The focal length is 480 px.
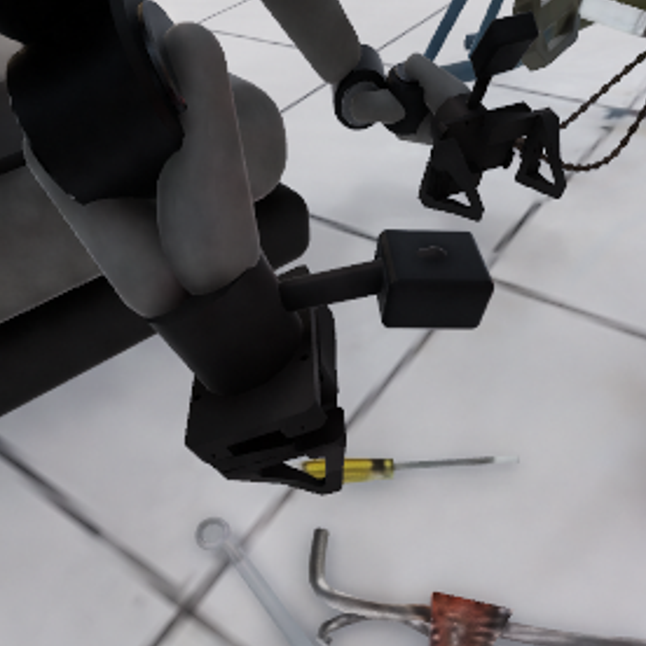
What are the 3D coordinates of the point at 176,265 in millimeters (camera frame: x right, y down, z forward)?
(-57, -14, 188)

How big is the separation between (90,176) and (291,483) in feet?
0.550

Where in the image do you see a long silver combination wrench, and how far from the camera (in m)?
(303,644), 0.265 m

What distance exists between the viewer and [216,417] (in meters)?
0.209

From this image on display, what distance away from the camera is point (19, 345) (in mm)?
370

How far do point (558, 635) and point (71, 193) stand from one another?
0.350 metres

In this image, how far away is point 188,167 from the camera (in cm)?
18.5

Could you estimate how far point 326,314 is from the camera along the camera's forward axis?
271mm

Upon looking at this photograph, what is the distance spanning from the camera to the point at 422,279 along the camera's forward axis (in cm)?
19.8

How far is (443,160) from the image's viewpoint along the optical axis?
1.777ft

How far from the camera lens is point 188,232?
0.184 meters

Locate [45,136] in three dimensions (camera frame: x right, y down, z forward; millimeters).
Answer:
(-94, -53, 179)

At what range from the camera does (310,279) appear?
0.702 feet
